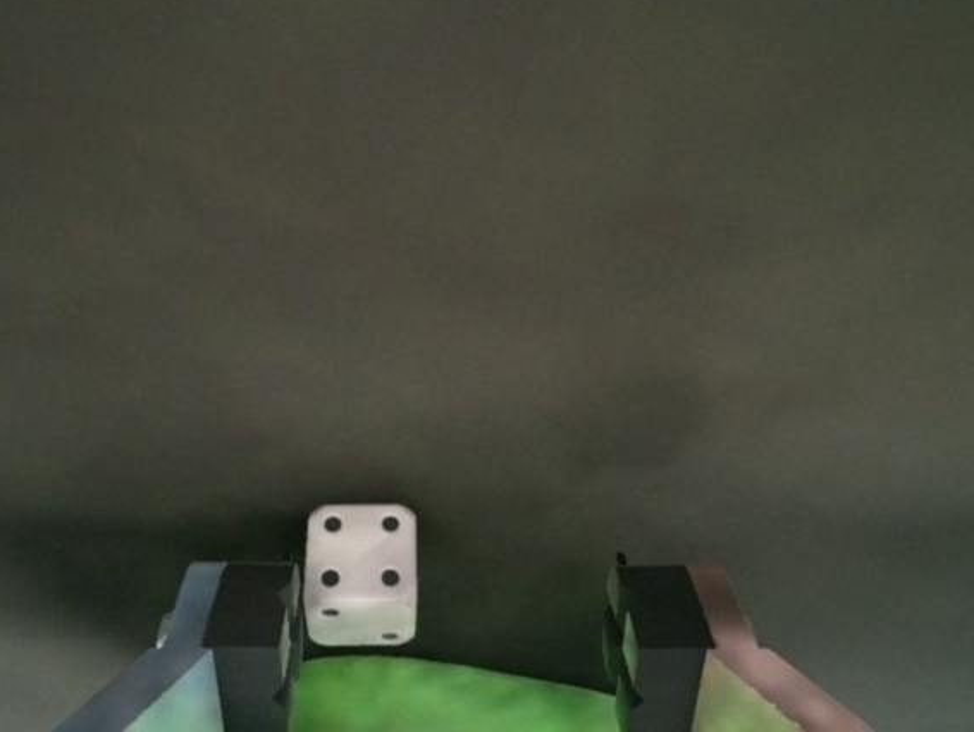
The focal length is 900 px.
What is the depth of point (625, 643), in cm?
11.5
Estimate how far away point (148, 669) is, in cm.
10.5
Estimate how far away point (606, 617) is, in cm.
12.7
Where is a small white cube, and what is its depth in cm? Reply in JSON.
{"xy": [379, 605], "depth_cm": 12.5}
